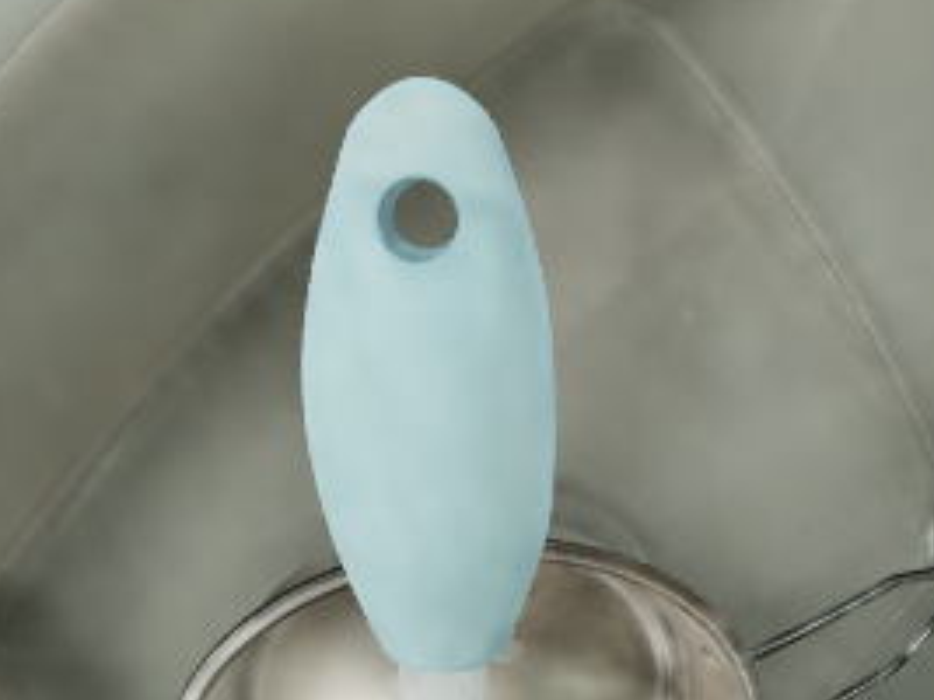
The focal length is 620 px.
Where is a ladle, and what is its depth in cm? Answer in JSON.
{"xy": [425, 390], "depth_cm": 4.2}
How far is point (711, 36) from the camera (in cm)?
8.6
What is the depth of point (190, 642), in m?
0.100
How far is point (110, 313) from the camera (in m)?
0.061
